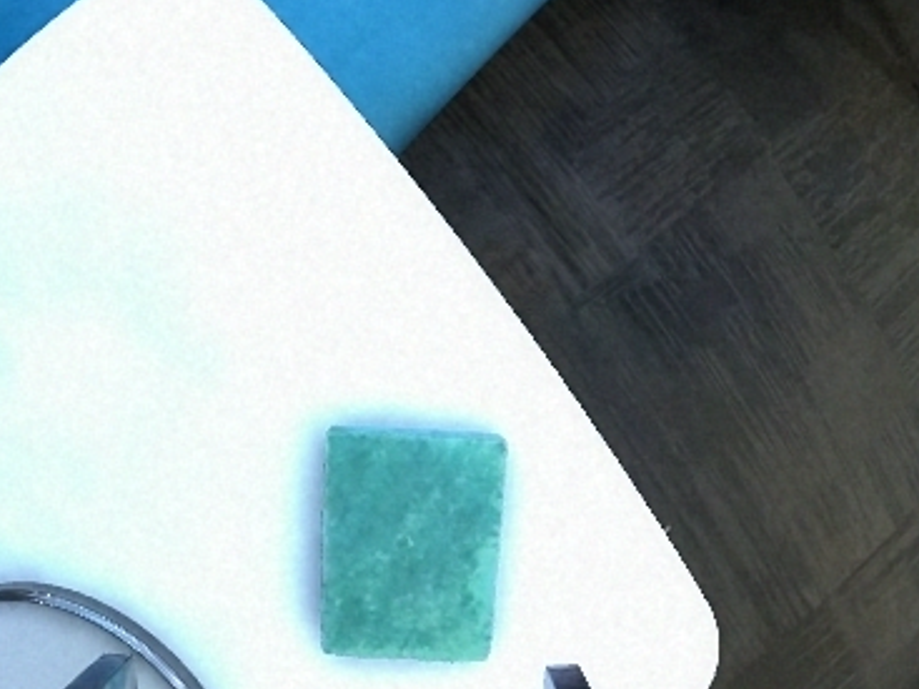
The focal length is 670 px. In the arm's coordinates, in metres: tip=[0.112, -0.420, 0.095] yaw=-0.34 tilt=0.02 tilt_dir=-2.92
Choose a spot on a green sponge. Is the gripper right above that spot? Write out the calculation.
Green sponge: at (411, 544)
Spot straight below the gripper: (370, 561)
Offset right in the image ≈ 0.014 m
Offset up in the image ≈ 0.006 m
Image right, in the arm's axes = (cos(yaw), sin(yaw)) = (cos(-0.34), sin(-0.34)) = (0.943, -0.333)
Image up, in the arm's axes = (-sin(yaw), cos(yaw)) = (0.333, 0.943)
Move = offset right × image right + offset up × image up = 0.014 × (0.943, -0.333) + 0.006 × (0.333, 0.943) = (0.015, 0.001) m
New position = tip + move = (0.112, -0.420) + (0.015, 0.001) = (0.127, -0.419) m
Distance to move = √(0.015² + 0.001²) = 0.015 m
Lined up (within 0.02 m)? 0.015 < 0.02, so yes
